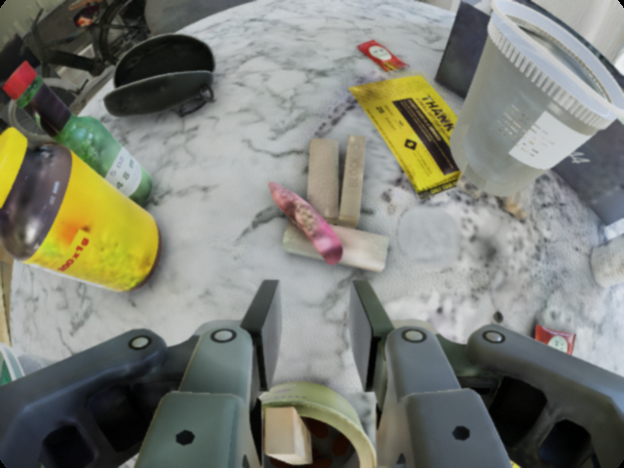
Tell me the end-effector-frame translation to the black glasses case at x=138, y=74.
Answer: Move the gripper 25.2 cm to the left, 21.9 cm up and 22.5 cm forward.
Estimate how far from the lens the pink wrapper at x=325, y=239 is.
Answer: Close to 18.8 cm.
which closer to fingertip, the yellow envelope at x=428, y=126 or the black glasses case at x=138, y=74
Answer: Closer one's the yellow envelope.
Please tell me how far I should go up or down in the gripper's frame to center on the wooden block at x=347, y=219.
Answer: It's 1.9 cm up in the gripper's frame.
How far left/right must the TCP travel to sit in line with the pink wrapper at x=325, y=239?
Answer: Something like 0.8 cm to the right.
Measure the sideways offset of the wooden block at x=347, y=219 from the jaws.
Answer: Roughly 2.4 cm to the right.
